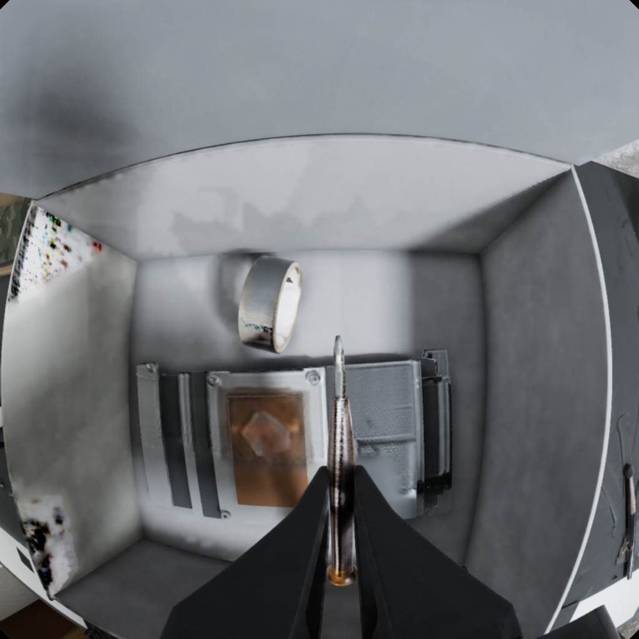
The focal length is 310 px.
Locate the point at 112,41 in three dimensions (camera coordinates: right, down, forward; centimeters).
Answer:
(-3.6, -4.8, 2.8)

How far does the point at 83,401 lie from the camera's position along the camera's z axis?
131mm

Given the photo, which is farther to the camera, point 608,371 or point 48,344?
point 48,344

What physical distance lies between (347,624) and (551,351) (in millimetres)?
157

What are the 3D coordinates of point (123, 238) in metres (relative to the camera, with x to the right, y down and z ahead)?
(-0.112, -0.047, 0.147)

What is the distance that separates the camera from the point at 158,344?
0.578 ft

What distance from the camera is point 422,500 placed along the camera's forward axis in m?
0.140

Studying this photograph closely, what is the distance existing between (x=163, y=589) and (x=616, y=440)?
0.315 m

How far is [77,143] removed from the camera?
0.197 feet

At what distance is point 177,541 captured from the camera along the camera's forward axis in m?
0.154

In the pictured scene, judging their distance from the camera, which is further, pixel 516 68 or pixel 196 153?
pixel 196 153

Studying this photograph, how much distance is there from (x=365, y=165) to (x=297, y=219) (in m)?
0.049

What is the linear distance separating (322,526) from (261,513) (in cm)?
9.6

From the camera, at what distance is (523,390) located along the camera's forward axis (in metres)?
0.116

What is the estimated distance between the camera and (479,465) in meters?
0.148

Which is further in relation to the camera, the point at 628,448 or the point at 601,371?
the point at 628,448

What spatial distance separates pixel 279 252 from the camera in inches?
7.01

